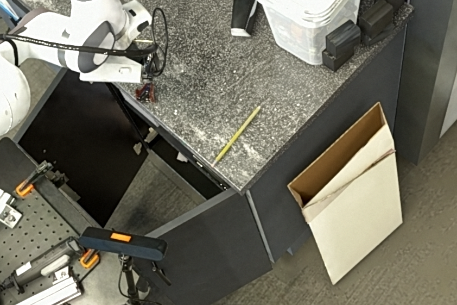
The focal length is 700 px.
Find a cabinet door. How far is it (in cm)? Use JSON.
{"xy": [226, 261], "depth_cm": 194.3}
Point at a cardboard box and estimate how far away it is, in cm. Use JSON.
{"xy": [351, 213], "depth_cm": 195.5}
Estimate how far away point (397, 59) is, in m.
1.874
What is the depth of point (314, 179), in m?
1.847
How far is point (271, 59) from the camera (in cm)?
169.4
